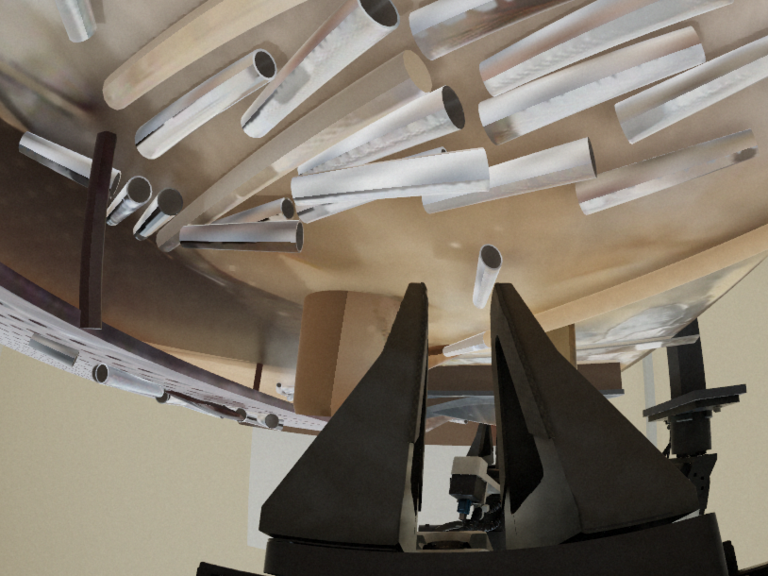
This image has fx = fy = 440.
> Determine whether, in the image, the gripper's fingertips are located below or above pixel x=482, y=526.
Above.
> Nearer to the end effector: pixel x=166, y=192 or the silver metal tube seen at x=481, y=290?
The silver metal tube seen at x=481, y=290.
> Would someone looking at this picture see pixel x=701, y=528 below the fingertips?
Yes.
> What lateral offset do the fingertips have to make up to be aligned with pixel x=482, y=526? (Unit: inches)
2.0 in right.
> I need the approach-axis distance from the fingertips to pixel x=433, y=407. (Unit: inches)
2.2 in.
